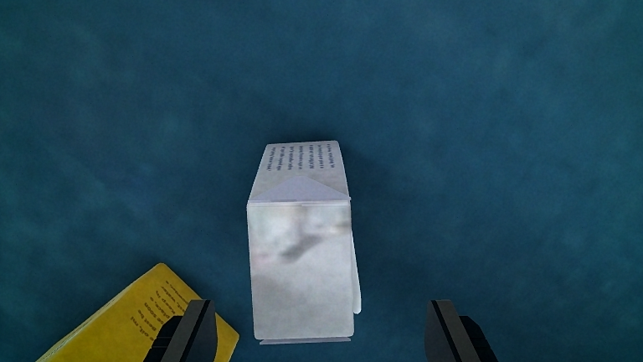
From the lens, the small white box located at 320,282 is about 177 mm away.
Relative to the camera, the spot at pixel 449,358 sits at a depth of 123 mm.
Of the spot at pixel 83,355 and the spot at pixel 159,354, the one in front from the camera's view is the spot at pixel 159,354.
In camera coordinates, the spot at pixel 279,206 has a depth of 166 mm.
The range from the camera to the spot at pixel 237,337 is 285 mm.
